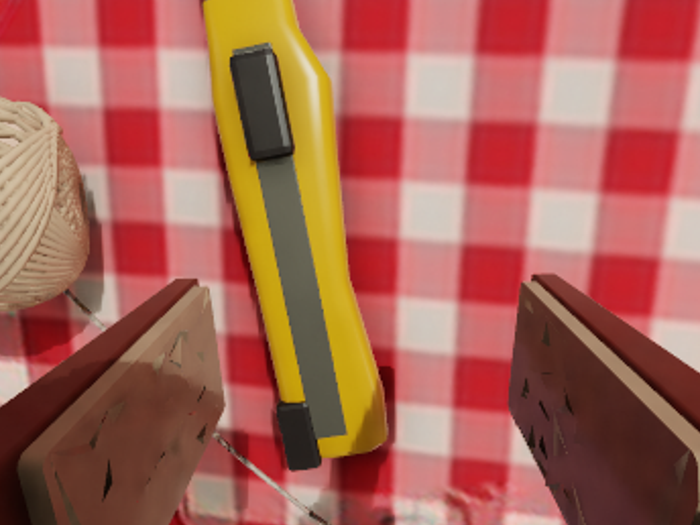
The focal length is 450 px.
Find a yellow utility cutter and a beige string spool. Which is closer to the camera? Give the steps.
Yellow utility cutter: at (298, 259), depth: about 12.2 cm
Beige string spool: at (9, 222), depth: about 9.8 cm
Compare the depths: 9.8 < 12.2
Closer: beige string spool
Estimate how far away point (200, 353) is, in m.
0.064
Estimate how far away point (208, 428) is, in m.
0.068
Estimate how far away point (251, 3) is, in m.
0.114
